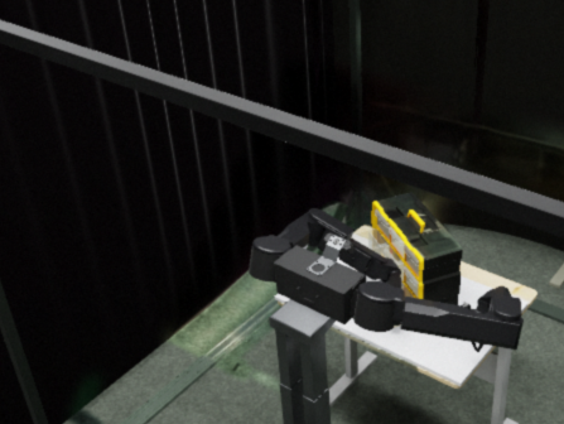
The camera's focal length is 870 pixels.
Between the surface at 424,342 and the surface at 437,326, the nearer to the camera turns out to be the surface at 437,326.
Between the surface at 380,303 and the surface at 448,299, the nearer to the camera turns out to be the surface at 380,303.
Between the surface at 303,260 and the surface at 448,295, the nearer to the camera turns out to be the surface at 303,260.
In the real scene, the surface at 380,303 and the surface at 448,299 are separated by 0.72 m, point to point.
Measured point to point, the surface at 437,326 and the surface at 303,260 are 0.44 m apart.
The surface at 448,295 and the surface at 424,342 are 0.18 m apart.
